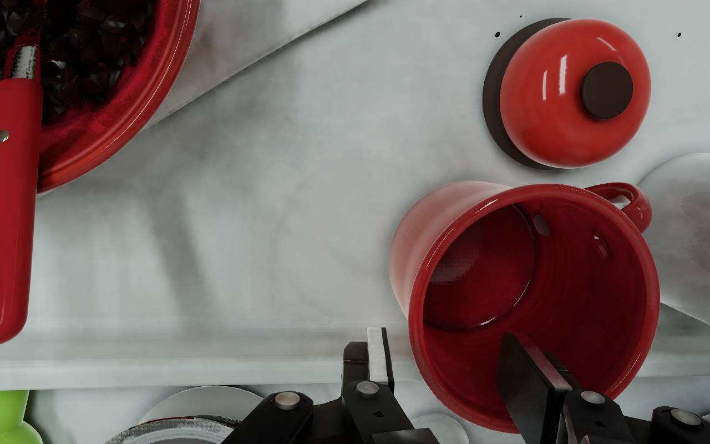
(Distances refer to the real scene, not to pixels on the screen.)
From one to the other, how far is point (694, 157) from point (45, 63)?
29.3 cm

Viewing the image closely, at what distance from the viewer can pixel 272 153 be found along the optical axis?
0.232 metres

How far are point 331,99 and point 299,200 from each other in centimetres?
4.9

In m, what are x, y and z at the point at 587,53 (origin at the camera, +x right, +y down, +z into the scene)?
(0.094, -0.068, 0.203)

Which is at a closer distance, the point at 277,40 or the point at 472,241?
the point at 277,40

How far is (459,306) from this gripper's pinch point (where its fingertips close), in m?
0.091

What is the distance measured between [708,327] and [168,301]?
0.285 m

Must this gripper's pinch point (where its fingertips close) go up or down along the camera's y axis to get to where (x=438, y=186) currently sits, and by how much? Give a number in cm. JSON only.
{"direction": "up", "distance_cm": 6.2}

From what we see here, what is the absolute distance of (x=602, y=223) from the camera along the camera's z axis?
0.177 metres

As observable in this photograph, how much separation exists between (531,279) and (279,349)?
0.430 ft

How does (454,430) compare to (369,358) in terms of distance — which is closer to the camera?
(369,358)

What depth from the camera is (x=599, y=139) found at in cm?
21.0

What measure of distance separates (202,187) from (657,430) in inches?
7.61

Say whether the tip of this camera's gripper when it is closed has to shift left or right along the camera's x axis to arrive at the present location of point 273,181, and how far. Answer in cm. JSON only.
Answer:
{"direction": "left", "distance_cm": 6.7}

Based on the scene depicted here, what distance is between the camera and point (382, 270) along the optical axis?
248 mm

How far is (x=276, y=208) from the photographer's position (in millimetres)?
237

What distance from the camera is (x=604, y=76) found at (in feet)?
0.651

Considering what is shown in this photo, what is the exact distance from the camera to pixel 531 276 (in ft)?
0.837

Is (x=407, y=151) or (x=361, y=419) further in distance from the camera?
(x=407, y=151)

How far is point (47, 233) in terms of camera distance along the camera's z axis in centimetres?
22.7

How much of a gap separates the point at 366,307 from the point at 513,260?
0.256ft

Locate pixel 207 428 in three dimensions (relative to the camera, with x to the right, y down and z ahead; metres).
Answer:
(-0.063, 0.089, 0.214)

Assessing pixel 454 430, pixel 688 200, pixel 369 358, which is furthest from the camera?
pixel 454 430

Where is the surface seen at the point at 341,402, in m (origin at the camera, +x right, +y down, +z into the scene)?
(-0.003, 0.044, 0.122)

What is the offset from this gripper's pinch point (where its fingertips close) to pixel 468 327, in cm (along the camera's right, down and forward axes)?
(3.0, 0.9, 9.1)

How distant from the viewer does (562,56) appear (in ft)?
0.666

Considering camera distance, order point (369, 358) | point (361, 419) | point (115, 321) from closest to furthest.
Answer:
point (361, 419) → point (369, 358) → point (115, 321)
